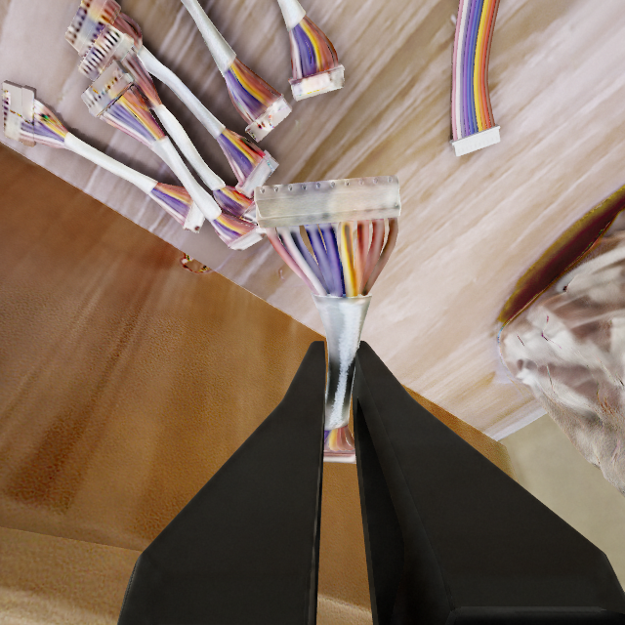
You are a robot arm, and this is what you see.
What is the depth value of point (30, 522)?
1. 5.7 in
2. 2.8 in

1.

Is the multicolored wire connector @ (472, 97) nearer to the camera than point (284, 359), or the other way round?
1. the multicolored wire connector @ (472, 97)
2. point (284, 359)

1.

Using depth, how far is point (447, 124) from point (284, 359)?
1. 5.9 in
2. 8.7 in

1.

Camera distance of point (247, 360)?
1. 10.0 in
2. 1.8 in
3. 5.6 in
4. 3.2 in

1.

